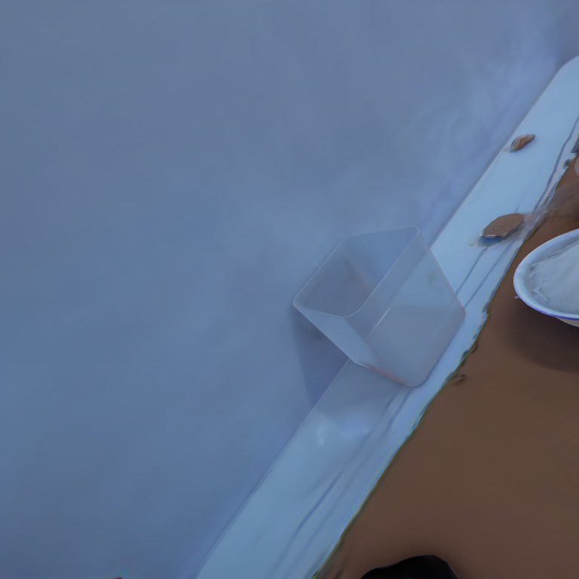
Operator: How far apart, point to point, are the small brown slab at [503, 222] and the clear plastic bin at [366, 296]? No need to be exact.
Robot: ~9 inches
Operator: How far apart, point to point, are the spot at [500, 497] and the spot at [563, 224]? No need to be exact.
Robot: ~13 inches
Operator: How far apart, point to point, are the spot at [387, 556] and the spot at [561, 544]? No need to be exact.
Robot: ~5 inches
Operator: How far apart, point to point, are the spot at [574, 503] and the spot at [445, 482]? No need to be exact.
Robot: ~3 inches
Operator: Which is closer to the camera if you compare the clear plastic bin at [366, 296] and the spot at [561, 544]?
Robot: The closer one is the spot at [561, 544].
